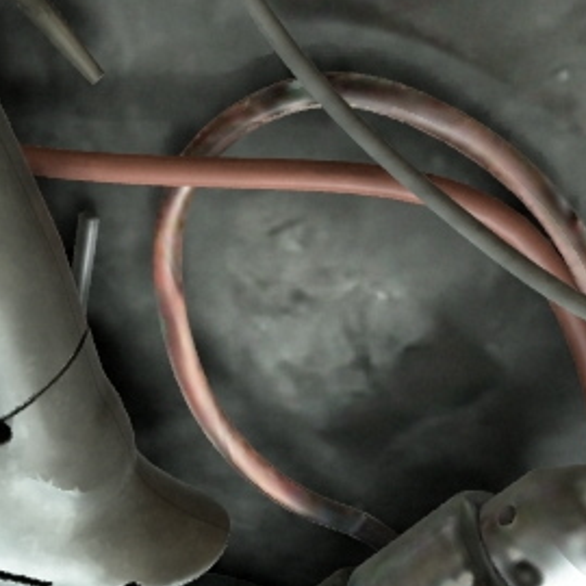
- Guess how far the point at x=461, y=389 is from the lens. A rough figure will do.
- It's about 22cm away.
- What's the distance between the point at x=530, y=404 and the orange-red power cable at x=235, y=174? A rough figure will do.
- Somewhere around 8cm.
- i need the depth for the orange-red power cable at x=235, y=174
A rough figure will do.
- 19cm or so.
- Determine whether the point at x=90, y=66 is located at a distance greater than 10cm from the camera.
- Yes.
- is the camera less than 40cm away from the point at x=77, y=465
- Yes.
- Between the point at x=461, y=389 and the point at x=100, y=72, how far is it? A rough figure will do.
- Straight line: 10cm.
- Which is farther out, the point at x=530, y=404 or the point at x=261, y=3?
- The farther one is the point at x=530, y=404.
